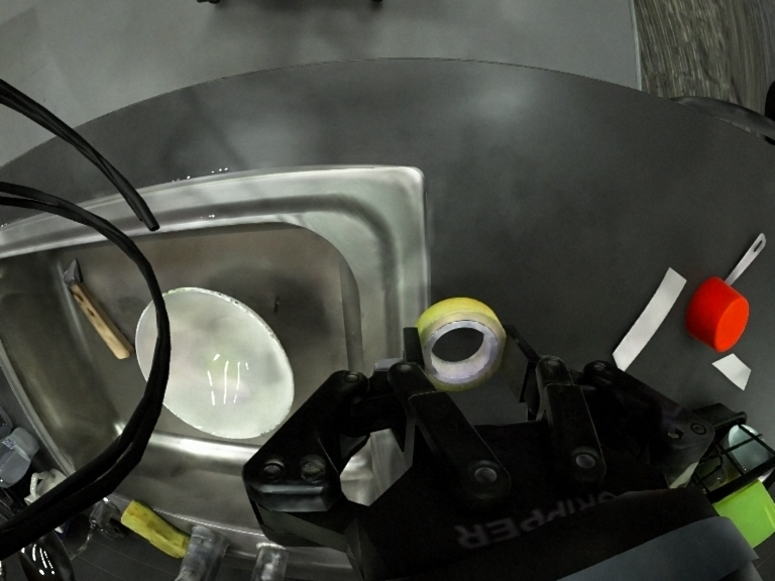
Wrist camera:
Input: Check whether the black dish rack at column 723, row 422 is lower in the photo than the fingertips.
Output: Yes.
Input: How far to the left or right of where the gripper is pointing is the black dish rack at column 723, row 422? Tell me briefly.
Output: Around 28.6cm to the right.
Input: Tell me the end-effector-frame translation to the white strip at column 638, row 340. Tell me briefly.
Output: 15.8cm to the right, 2.6cm down and 4.6cm forward in the gripper frame.
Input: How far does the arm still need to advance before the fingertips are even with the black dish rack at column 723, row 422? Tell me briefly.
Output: Close to 0.9cm.
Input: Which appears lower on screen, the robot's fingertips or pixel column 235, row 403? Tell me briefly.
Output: Pixel column 235, row 403 is lower in the image.
